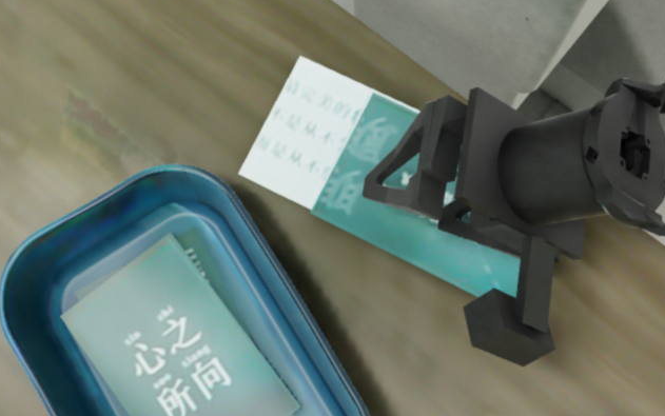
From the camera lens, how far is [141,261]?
650 millimetres

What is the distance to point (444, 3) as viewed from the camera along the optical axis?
2.265ft

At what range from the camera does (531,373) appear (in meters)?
0.637

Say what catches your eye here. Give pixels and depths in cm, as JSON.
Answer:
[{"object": "dark blue plastic tray", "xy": [84, 412], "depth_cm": 61.5}, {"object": "booklet", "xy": [149, 306], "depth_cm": 64.4}]

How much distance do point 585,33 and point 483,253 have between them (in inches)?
18.73

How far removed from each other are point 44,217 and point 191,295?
12.1 centimetres

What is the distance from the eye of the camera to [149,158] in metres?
0.672

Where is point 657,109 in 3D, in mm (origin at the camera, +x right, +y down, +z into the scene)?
(170, -52, 526)

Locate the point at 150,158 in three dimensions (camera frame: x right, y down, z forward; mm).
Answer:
(-127, -35, 672)

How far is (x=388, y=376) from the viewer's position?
640 millimetres

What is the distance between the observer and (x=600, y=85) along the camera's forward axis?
1077 mm

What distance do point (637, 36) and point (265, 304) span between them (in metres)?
0.559

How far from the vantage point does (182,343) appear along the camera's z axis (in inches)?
25.15

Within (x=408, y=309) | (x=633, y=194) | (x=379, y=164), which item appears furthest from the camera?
(x=408, y=309)

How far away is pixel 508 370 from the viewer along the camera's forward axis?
25.12 inches

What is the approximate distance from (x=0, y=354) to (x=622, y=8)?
2.261 feet

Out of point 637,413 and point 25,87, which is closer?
point 637,413

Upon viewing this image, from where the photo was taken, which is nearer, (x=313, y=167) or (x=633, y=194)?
(x=633, y=194)
